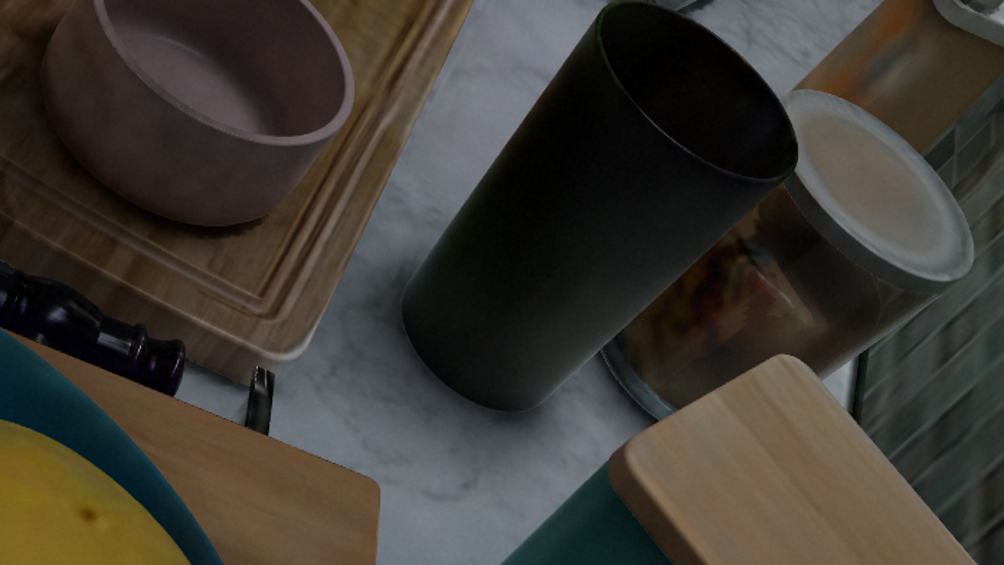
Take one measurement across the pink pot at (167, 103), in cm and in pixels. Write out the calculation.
True size ≈ 10.4 cm
Edges: (73, 1), (313, 161)
Apparent size = √((313 − 73)² + (161 − 1)²) = 288 px
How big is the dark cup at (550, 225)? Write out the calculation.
True size ≈ 17.5 cm
Edges: (415, 350), (738, 53)
Apparent size = √((738 − 415)² + (350 − 53)²) = 439 px
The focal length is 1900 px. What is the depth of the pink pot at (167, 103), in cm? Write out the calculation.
Distance = focal length × true size / apparent size = 1900 × 10.4 / 288 = 68.6 cm
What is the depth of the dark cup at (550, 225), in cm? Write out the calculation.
Distance = focal length × true size / apparent size = 1900 × 17.5 / 439 = 75.7 cm
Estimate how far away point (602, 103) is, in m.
0.69
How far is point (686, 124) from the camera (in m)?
0.77
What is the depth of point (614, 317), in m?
0.74
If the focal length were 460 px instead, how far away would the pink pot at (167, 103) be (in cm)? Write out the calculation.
Distance = focal length × true size / apparent size = 460 × 10.4 / 288 = 16.6 cm
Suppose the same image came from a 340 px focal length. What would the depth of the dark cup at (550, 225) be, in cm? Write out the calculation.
Distance = focal length × true size / apparent size = 340 × 17.5 / 439 = 13.6 cm
